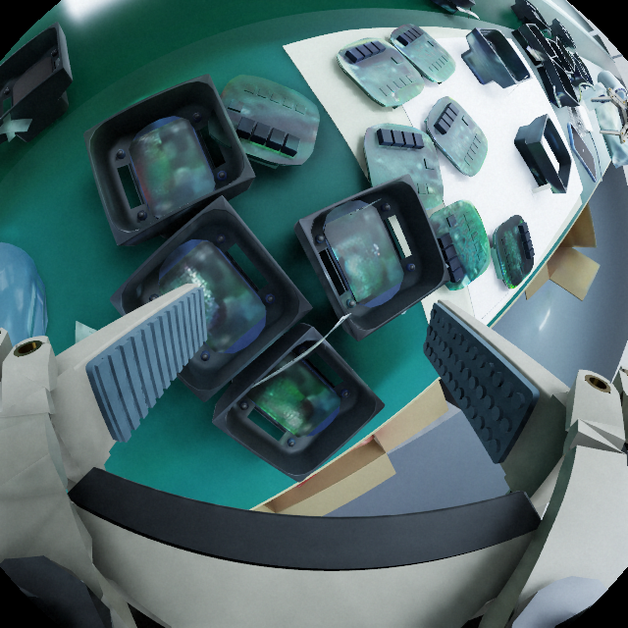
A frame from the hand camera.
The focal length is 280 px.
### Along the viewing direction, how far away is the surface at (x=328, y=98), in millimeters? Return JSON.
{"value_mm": 194}

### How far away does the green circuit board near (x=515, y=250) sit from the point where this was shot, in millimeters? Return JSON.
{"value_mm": 268}

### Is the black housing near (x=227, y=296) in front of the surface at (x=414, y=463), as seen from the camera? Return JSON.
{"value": true}

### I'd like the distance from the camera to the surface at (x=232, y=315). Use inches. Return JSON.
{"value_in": 7.2}

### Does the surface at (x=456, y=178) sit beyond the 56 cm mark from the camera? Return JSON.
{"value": false}

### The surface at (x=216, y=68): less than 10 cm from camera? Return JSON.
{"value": false}

